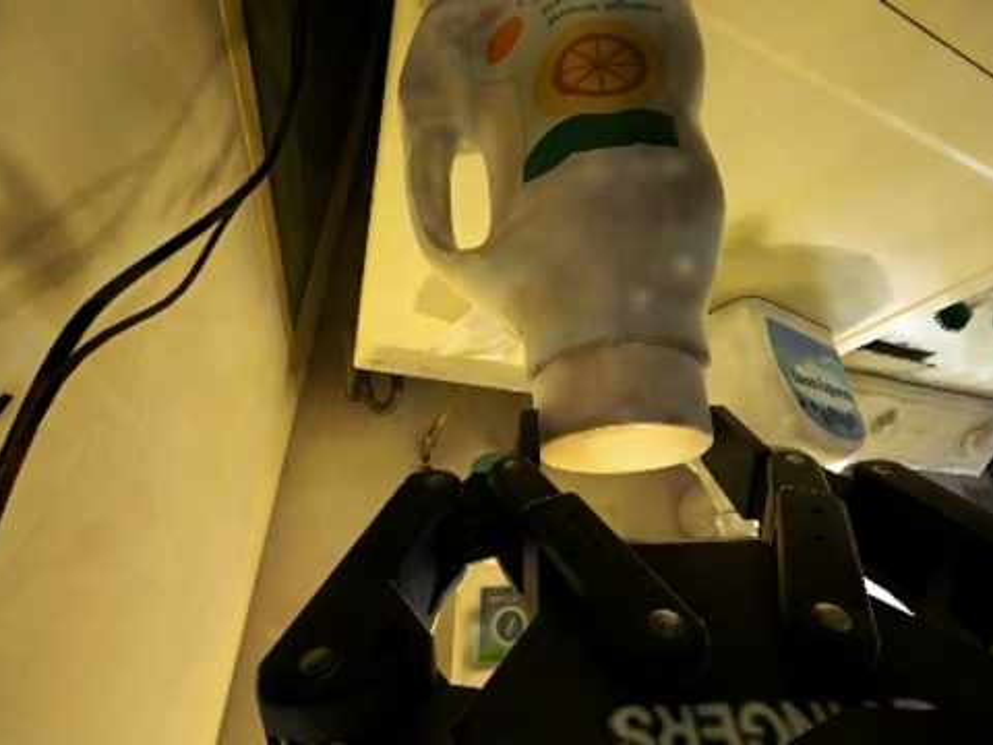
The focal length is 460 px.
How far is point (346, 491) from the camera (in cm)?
88.1
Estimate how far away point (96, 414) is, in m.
0.240
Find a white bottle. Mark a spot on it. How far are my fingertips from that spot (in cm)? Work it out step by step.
Where the fingertips would meet: at (619, 427), depth ≈ 16.7 cm
White bottle: at (592, 197), depth ≈ 15.8 cm
Forward = object depth − fingertip depth = 15.8 − 16.7 = -0.9 cm
Right of the fingertips ≈ -1.0 cm
Down from the fingertips ≈ -7.9 cm
Straight-line distance = √(forward² + right² + down²) = √((-0.9)² + (-1.0)² + (-7.9)²) = 8.0 cm
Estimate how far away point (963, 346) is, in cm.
89.1
